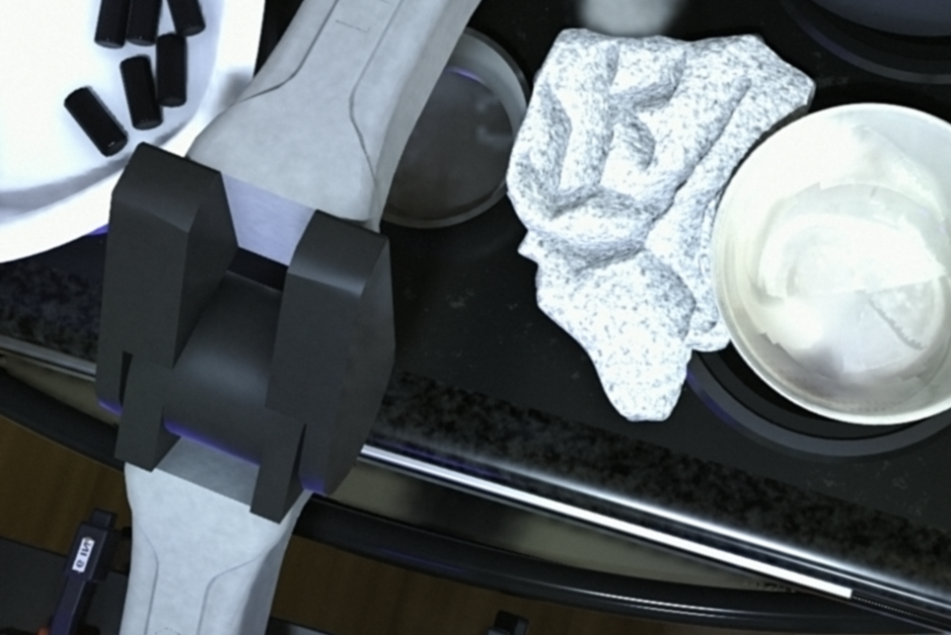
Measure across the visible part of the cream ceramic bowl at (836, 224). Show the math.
Real size ≈ 15.6 cm
Edges: (873, 102), (873, 424)
Size in pixels = 424 − 102 = 322 px
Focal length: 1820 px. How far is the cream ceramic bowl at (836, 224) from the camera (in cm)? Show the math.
Distance from the camera = focal length × real size / size in pixels = 1820 × 15.6 / 322 = 88.2 cm
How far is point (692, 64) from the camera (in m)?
0.92
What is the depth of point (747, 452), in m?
0.94
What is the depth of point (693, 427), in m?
0.95
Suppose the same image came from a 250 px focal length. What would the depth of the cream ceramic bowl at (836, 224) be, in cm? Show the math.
Distance from the camera = focal length × real size / size in pixels = 250 × 15.6 / 322 = 12.1 cm
